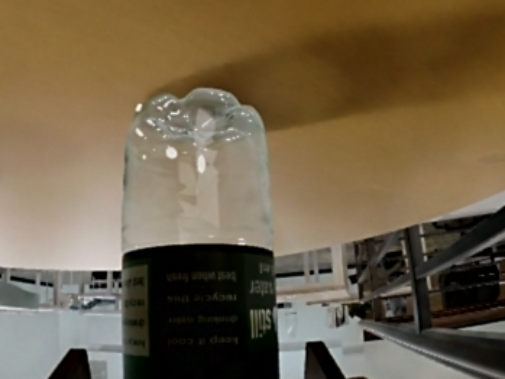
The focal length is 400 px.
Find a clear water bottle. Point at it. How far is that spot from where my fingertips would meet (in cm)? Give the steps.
Where the fingertips would meet: at (197, 356), depth ≈ 15.6 cm
Clear water bottle: at (196, 210), depth ≈ 13.8 cm
Forward = object depth − fingertip depth = 13.8 − 15.6 = -1.8 cm
Right of the fingertips ≈ 0.1 cm
Down from the fingertips ≈ -6.0 cm
Distance = √(forward² + right² + down²) = √((-1.8)² + 0.1² + (-6.0)²) = 6.3 cm
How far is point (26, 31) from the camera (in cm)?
11.8
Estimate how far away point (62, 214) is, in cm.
33.6
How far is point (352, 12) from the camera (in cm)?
11.7
